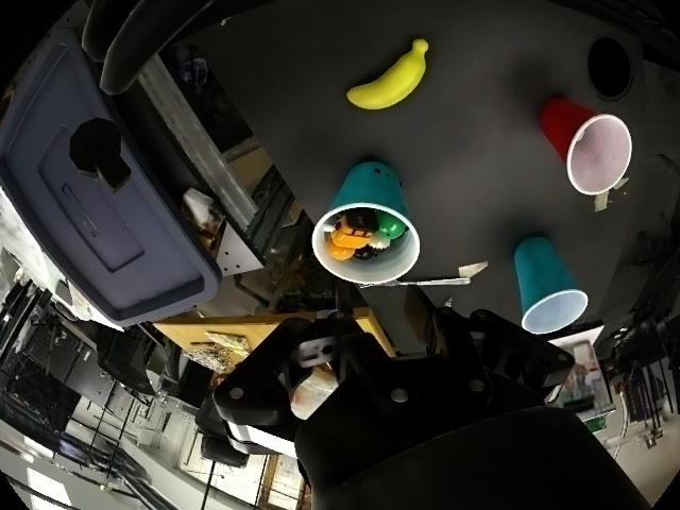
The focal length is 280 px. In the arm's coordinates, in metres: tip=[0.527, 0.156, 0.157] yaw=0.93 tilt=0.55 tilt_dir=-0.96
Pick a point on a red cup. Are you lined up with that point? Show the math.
Red cup: at (593, 156)
Going straight down, the gripper lands at: (382, 212)
Offset right in the image ≈ 0.211 m
Offset up in the image ≈ 0.092 m
Image right, in the arm's axes = (cos(yaw), sin(yaw)) = (cos(0.93), sin(0.93)) = (0.598, 0.802)
Image up, in the arm's axes = (-sin(yaw), cos(yaw)) = (-0.802, 0.598)
Move = offset right × image right + offset up × image up = 0.211 × (0.598, 0.802) + 0.092 × (-0.802, 0.598) = (0.052, 0.224) m
Target = tip + move = (0.527, 0.156) + (0.052, 0.224) = (0.579, 0.380) m
Length of the move = √(0.052² + 0.224²) = 0.230 m
Lined up (within 0.02 m)? 0.230 ≥ 0.02, so no
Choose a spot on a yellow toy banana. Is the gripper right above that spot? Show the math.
Yellow toy banana: at (407, 82)
Going straight down, the gripper lands at: (382, 212)
Offset right in the image ≈ 0.008 m
Offset up in the image ≈ 0.101 m
Image right, in the arm's axes = (cos(yaw), sin(yaw)) = (cos(0.93), sin(0.93)) = (0.598, 0.802)
Image up, in the arm's axes = (-sin(yaw), cos(yaw)) = (-0.802, 0.598)
Move = offset right × image right + offset up × image up = 0.008 × (0.598, 0.802) + 0.101 × (-0.802, 0.598) = (-0.076, 0.067) m
Target = tip + move = (0.527, 0.156) + (-0.076, 0.067) = (0.451, 0.223) m
Length of the move = √((-0.076)² + 0.067²) = 0.101 m
Lined up (within 0.02 m)? 0.101 ≥ 0.02, so no
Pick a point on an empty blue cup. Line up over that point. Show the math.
Empty blue cup: at (549, 307)
Going straight down, the gripper lands at: (382, 212)
Offset right in the image ≈ 0.274 m
Offset up in the image ≈ -0.121 m
Image right, in the arm's axes = (cos(yaw), sin(yaw)) = (cos(0.93), sin(0.93)) = (0.598, 0.802)
Image up, in the arm's axes = (-sin(yaw), cos(yaw)) = (-0.802, 0.598)
Move = offset right × image right + offset up × image up = 0.274 × (0.598, 0.802) + (-0.121) × (-0.802, 0.598) = (0.261, 0.147) m
Target = tip + move = (0.527, 0.156) + (0.261, 0.147) = (0.788, 0.303) m
Length of the move = √(0.261² + 0.147²) = 0.300 m
Lined up before the move (within 0.02 m)? 0.300 ≥ 0.02, so no
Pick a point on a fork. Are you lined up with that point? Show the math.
Fork: at (424, 283)
Going straight down, the gripper lands at: (382, 212)
Offset right in the image ≈ 0.095 m
Offset up in the image ≈ -0.188 m
Image right, in the arm's axes = (cos(yaw), sin(yaw)) = (cos(0.93), sin(0.93)) = (0.598, 0.802)
Image up, in the arm's axes = (-sin(yaw), cos(yaw)) = (-0.802, 0.598)
Move = offset right × image right + offset up × image up = 0.095 × (0.598, 0.802) + (-0.188) × (-0.802, 0.598) = (0.208, -0.036) m
Target = tip + move = (0.527, 0.156) + (0.208, -0.036) = (0.735, 0.120) m
Length of the move = √(0.208² + (-0.036)²) = 0.211 m
Lined up (within 0.02 m)? 0.211 ≥ 0.02, so no
